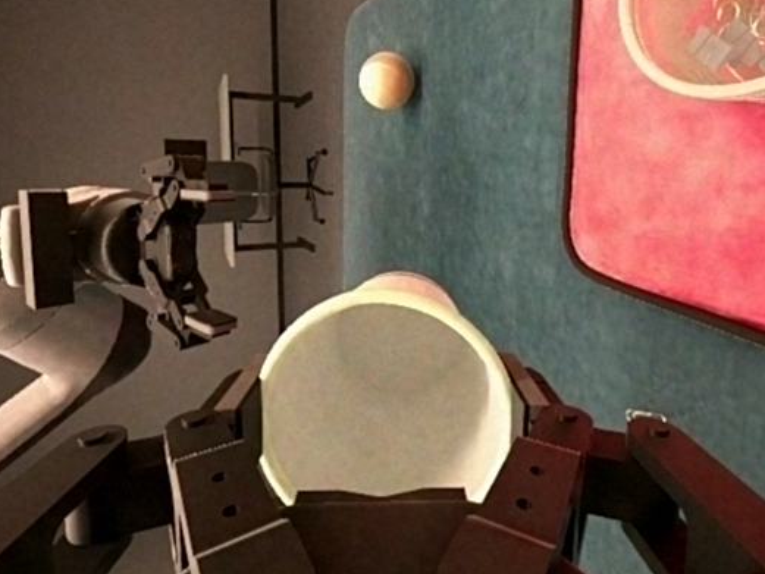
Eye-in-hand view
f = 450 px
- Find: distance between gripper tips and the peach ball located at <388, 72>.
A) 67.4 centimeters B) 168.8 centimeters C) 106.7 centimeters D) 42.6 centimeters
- D) 42.6 centimeters
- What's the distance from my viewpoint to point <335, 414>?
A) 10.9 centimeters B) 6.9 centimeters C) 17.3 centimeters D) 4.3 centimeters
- C) 17.3 centimeters
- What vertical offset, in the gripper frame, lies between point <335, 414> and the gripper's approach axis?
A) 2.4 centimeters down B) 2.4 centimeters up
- A) 2.4 centimeters down
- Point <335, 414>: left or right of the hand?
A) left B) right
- A) left
